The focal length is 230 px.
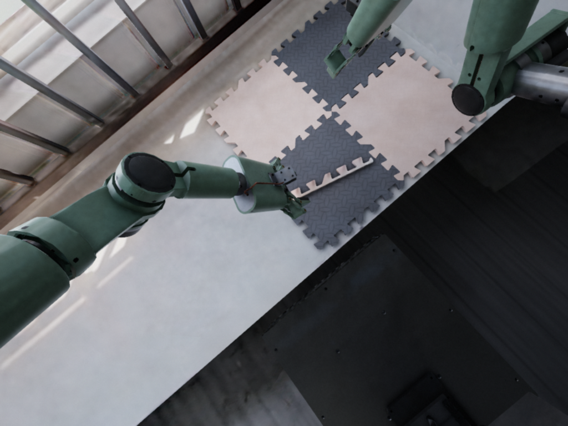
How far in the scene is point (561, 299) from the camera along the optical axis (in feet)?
3.084

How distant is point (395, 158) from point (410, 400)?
2.231ft

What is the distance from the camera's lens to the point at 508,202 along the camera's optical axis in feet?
3.383

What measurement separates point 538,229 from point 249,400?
1520mm

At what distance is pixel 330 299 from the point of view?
730mm

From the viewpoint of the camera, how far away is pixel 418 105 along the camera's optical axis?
0.619 metres

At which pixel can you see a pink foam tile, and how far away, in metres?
(251, 116), 0.694 metres

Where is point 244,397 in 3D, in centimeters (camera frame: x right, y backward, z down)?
(-18.4, -106.2, 87.2)

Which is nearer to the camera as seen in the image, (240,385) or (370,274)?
(370,274)

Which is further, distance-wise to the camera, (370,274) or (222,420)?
(222,420)

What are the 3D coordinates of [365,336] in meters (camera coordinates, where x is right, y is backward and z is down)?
(0.253, -0.696, 0.381)

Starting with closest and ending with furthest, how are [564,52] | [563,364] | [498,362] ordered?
[564,52] < [498,362] < [563,364]

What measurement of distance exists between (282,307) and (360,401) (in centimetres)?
50.5

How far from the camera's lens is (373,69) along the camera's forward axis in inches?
25.90

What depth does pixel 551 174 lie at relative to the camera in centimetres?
102.4

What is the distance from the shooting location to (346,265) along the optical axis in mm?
740

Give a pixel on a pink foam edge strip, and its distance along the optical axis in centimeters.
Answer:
(325, 182), 61.4 centimeters

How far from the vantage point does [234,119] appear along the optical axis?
70.1 centimetres

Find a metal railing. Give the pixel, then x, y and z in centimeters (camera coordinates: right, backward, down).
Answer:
(241,16), at (-12.1, -64.2, -56.0)

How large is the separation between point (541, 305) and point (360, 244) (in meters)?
0.763

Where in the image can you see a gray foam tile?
[359, 191]
